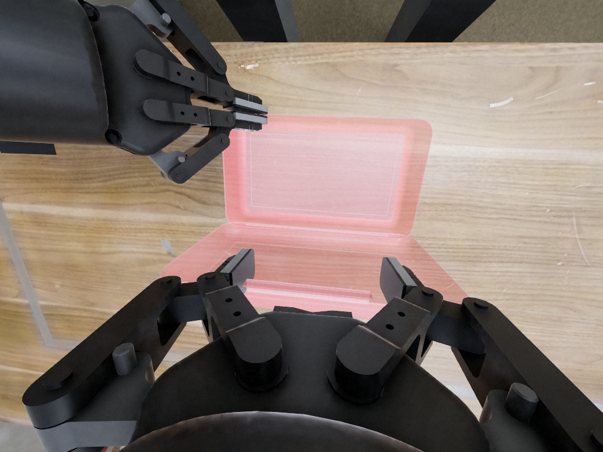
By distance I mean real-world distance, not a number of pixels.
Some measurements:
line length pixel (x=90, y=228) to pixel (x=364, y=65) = 43.2 cm
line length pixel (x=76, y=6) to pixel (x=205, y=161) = 9.6 cm
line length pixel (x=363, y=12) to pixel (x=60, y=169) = 117.7 cm
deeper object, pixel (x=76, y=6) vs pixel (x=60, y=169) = Pixel (x=60, y=169)
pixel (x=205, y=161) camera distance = 17.9 cm
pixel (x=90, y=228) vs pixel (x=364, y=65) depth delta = 9.3 cm
